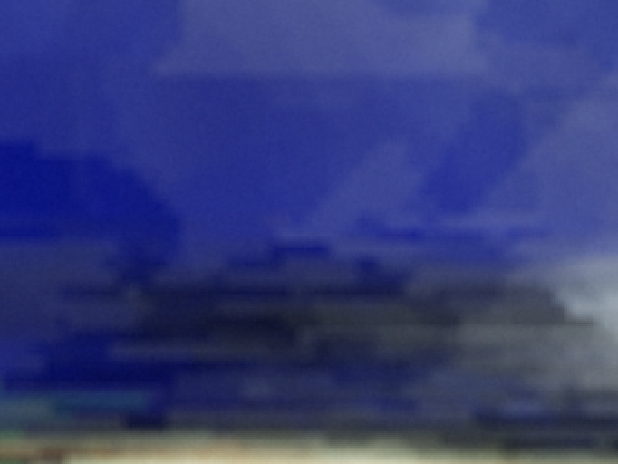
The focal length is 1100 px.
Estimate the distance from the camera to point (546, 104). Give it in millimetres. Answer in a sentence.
Point (546, 104) is at a depth of 24 mm.
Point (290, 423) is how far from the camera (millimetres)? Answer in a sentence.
The distance from the camera to point (290, 423) comes out to 23 mm.
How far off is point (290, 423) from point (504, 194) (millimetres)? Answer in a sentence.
The Euclidean distance from point (504, 194) to point (290, 423) measures 6 mm.
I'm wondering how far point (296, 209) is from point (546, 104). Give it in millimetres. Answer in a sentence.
A straight line from point (546, 104) to point (296, 209) would be 6 mm long.
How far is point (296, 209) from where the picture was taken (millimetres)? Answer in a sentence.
The camera depth at point (296, 209) is 23 mm.
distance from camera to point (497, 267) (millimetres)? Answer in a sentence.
Looking through the camera, point (497, 267) is about 22 mm away.
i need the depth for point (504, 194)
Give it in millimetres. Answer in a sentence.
The estimated depth of point (504, 194) from the camera is 23 mm.
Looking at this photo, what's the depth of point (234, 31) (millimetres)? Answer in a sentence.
The depth of point (234, 31) is 26 mm.
